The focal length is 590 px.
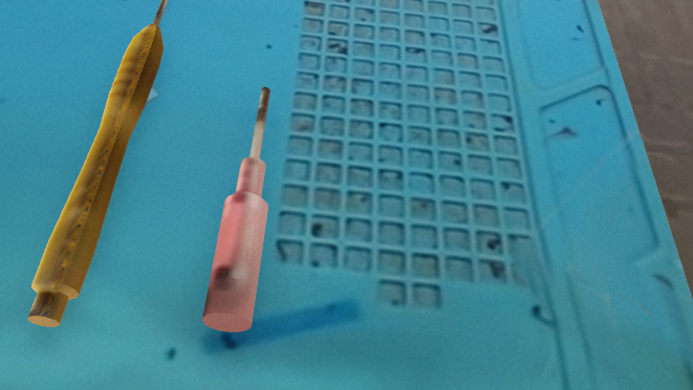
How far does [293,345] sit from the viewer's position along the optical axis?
0.122m

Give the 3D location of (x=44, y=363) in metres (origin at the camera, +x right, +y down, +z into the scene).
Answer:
(-0.060, 0.033, 0.114)

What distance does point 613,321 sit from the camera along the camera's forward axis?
0.135 m

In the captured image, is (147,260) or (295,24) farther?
(295,24)

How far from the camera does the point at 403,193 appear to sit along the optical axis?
0.148m

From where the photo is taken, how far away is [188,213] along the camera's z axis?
0.137 m

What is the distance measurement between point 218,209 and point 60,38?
0.073 metres

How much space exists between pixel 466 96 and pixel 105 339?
4.49 inches

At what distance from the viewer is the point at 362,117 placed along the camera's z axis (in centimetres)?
16.0

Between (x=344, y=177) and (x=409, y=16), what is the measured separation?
6.8 cm

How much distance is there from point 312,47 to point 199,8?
0.037 metres

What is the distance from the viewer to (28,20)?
0.544 feet

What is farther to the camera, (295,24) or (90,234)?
(295,24)

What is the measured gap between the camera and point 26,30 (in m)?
0.163

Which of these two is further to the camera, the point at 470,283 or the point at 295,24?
the point at 295,24

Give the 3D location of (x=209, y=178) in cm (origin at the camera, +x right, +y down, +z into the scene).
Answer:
(-3.4, -0.4, 14.3)

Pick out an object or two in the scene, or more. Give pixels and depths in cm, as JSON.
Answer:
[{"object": "yellow-orange screwdriver", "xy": [93, 191], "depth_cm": 13.0}, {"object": "small pink screwdriver", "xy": [233, 315], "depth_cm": 11.5}]

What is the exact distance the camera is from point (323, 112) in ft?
0.524
